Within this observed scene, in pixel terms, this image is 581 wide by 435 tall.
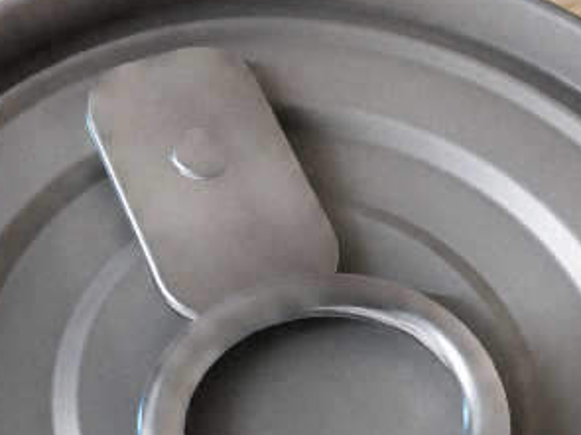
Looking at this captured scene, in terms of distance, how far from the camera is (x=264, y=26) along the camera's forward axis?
3.77 inches

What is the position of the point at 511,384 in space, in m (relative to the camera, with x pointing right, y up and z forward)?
(0.013, -0.010, 0.084)

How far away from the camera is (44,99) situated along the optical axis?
0.091 metres

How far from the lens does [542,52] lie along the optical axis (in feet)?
0.318

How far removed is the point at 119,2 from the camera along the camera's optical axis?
9.5 cm

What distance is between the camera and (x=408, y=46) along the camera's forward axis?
96 millimetres

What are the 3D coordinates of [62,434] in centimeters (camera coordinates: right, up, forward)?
(-1.4, -1.3, 7.9)

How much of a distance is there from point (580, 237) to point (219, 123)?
0.025 meters

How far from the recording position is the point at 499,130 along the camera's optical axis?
0.307ft

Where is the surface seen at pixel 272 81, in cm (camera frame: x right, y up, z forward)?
(-0.1, 0.9, 9.4)

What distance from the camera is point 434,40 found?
0.322 ft

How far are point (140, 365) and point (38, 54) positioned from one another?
2.5 centimetres

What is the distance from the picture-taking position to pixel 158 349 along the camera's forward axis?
0.270ft

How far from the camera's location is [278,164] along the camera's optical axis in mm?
88
